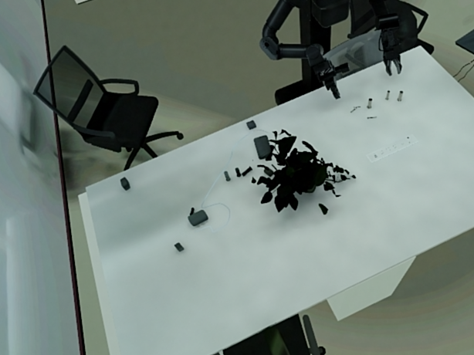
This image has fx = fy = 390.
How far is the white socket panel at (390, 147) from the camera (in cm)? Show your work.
Real size ≈ 29.3 cm
Edges: (368, 158), (415, 137)
Size in the image = √((415 − 368)² + (158 − 137)²) = 51 px
Distance from the camera = focal length × real size / size in the image = 390 × 29.3 / 51 = 224.1 cm
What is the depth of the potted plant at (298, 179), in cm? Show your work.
Real size ≈ 32.6 cm
Edges: (285, 207), (314, 149)
Size in the image = √((314 − 285)² + (207 − 149)²) = 65 px
Distance from the camera = focal length × real size / size in the image = 390 × 32.6 / 65 = 195.6 cm
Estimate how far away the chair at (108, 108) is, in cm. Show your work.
Real size ≈ 55.4 cm
Edges: (82, 138), (133, 80)
Size in the image = √((133 − 82)² + (138 − 80)²) = 77 px
Distance from the camera = focal length × real size / size in the image = 390 × 55.4 / 77 = 280.6 cm
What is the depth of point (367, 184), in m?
2.027
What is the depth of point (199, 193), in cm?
212.7
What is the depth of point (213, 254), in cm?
193.8
